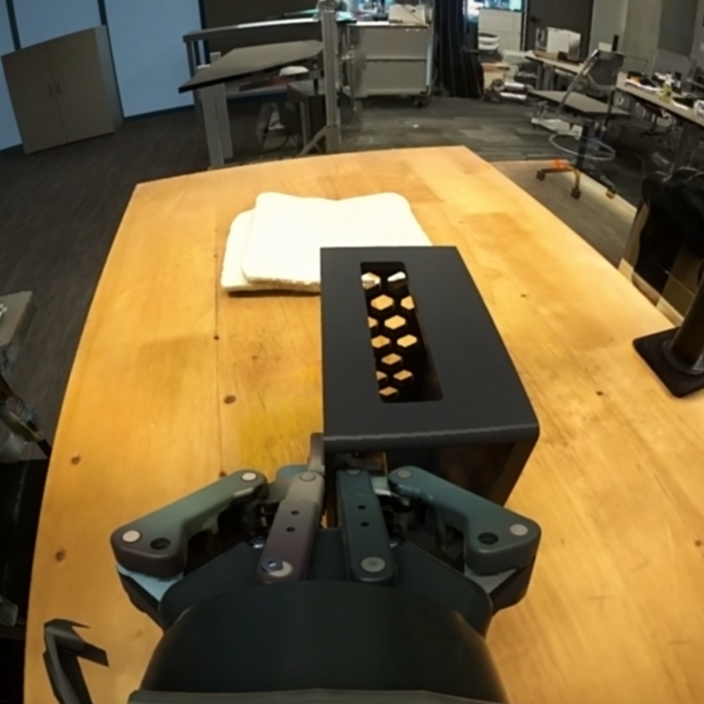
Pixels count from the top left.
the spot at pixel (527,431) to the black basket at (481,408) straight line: 1.9 cm
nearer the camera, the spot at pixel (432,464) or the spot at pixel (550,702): the spot at pixel (550,702)
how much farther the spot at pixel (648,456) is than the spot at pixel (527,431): 14.6 cm
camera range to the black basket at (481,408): 16.5 cm
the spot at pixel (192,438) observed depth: 32.8 cm
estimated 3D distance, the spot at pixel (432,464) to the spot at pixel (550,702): 16.8 cm
